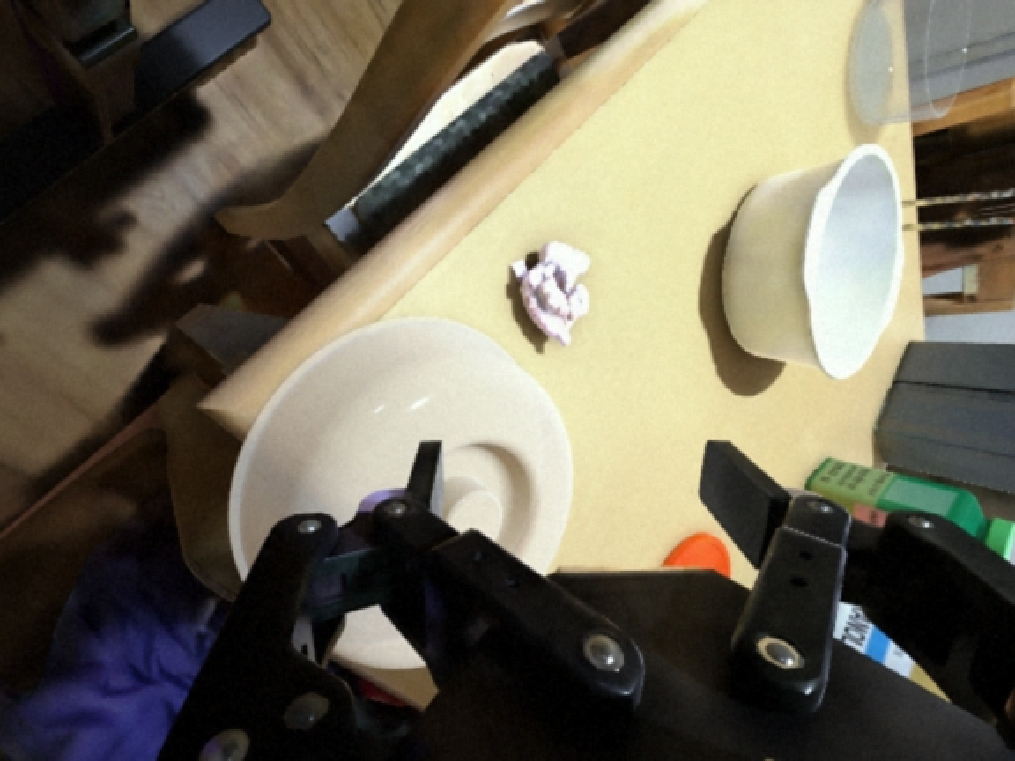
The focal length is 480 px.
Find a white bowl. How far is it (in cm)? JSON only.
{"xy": [793, 259], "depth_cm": 39.7}
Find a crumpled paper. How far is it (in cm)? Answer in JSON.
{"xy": [561, 303], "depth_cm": 30.0}
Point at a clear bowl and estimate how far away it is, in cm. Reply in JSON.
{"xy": [911, 60], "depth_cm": 49.7}
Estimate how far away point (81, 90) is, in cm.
21.8
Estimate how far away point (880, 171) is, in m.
0.449
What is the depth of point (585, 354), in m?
0.365
